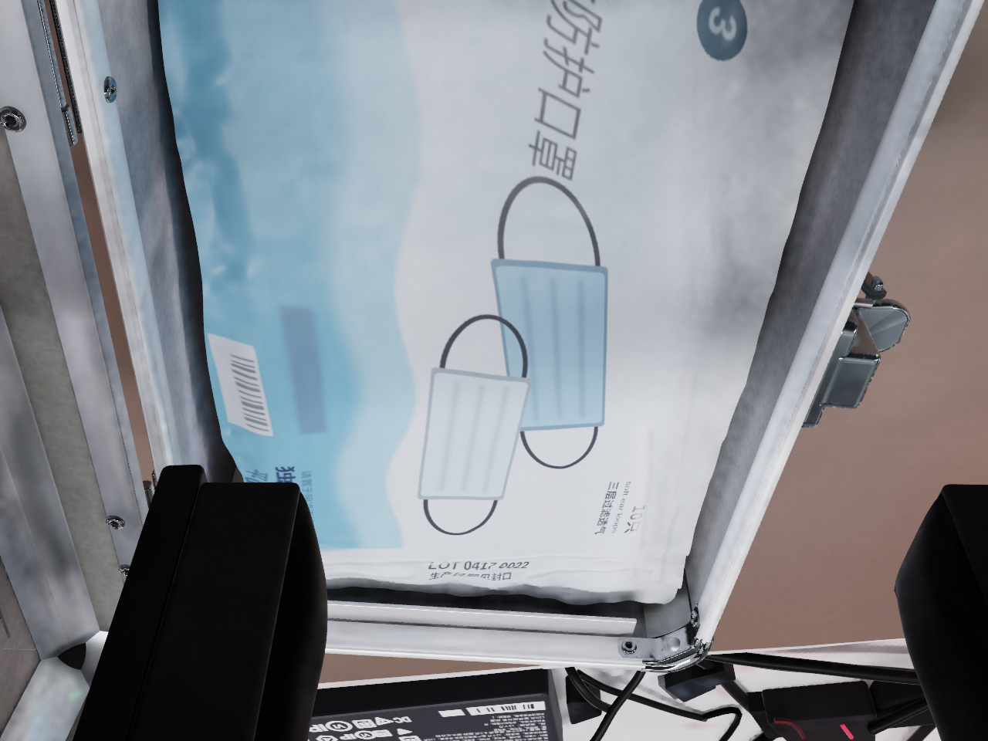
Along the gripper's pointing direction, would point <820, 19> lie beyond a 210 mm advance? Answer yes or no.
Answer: No.
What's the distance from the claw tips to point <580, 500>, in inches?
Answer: 6.6 in.
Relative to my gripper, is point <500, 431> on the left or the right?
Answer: Left.
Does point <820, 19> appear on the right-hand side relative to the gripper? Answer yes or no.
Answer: Yes.
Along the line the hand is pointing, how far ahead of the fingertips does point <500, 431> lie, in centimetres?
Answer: 10.3 cm.
